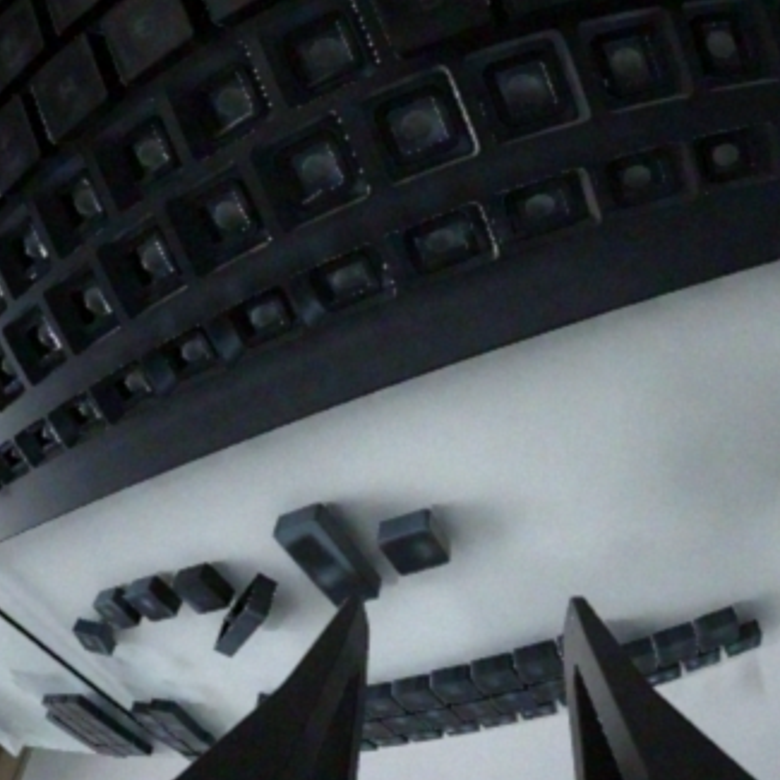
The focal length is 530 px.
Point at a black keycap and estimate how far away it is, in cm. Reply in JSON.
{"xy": [409, 546], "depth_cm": 13.8}
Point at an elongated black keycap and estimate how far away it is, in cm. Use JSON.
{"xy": [313, 524], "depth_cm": 13.3}
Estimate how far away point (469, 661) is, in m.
0.185
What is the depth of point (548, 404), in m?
0.126
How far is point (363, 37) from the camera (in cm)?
7.2
